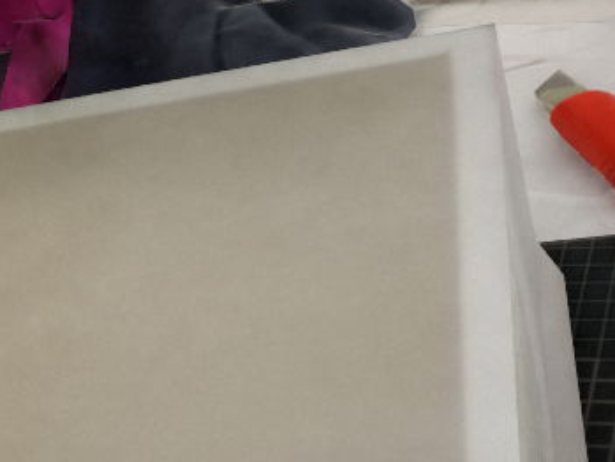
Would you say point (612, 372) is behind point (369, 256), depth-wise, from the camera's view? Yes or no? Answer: Yes.
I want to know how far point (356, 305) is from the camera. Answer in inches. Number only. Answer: 15.8
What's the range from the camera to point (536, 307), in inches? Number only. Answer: 19.4
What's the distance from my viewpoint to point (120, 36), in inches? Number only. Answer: 27.6
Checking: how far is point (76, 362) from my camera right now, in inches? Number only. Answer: 16.2
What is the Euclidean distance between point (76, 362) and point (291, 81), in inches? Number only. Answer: 5.3
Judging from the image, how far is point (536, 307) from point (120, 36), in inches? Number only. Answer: 11.1
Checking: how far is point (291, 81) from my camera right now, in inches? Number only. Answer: 19.7
